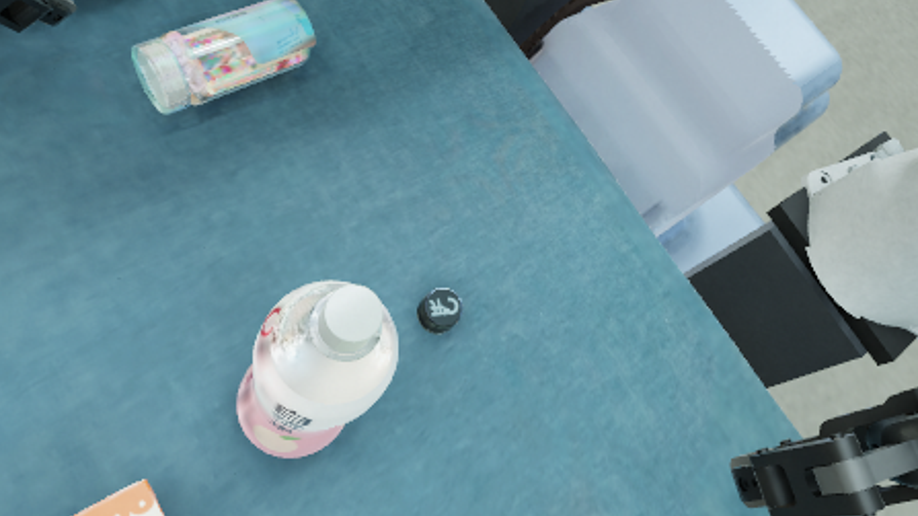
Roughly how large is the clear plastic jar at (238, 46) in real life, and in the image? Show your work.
True size ~ 9.8 cm
Endpoints: (181, 69), (308, 20)
Size in the image = sqrt((308 - 181)**2 + (69 - 20)**2) = 136 px
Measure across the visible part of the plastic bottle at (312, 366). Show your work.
True size ~ 6.4 cm
Endpoints: (265, 319), (360, 415)
Size in the image = sqrt((360 - 265)**2 + (415 - 319)**2) = 135 px
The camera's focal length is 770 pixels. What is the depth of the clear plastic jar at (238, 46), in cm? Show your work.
Distance = focal length * true size / size in the image = 770 * 9.8 / 136 = 55.5 cm
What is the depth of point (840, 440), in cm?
26.0
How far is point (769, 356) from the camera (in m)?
0.793
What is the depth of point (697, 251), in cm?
126.5
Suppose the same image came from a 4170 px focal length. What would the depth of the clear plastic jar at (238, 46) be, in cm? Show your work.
Distance = focal length * true size / size in the image = 4170 * 9.8 / 136 = 300.5 cm
